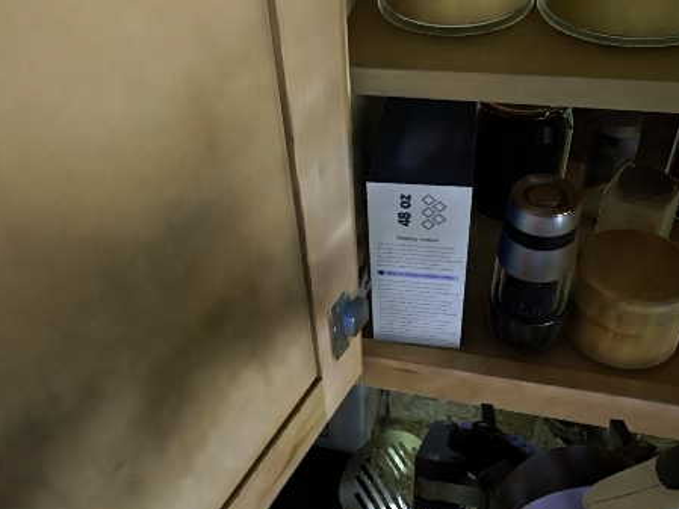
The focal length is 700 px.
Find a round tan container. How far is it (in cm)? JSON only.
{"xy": [632, 290], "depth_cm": 50.2}
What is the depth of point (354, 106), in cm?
53.8
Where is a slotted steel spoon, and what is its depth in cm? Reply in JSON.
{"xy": [348, 499], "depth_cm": 75.5}
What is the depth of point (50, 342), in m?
0.265
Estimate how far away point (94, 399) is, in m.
0.297
